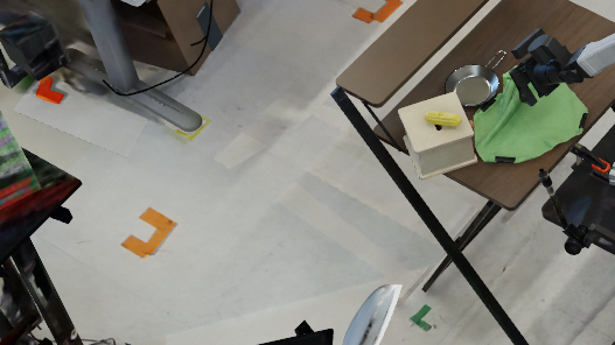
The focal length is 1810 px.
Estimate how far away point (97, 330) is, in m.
5.127
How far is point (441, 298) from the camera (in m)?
5.052
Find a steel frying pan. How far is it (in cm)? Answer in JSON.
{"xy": [477, 83], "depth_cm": 458.7}
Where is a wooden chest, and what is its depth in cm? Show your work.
Location: (420, 139)
Endpoints: (428, 100), (451, 170)
Size in the image = sqrt((451 - 428)^2 + (170 - 100)^2) = 74 px
Real size ≈ 17.9 cm
Depth = focal length * real size / size in the image = 1810 * 17.9 / 74 = 437.8 cm
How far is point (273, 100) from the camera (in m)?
5.593
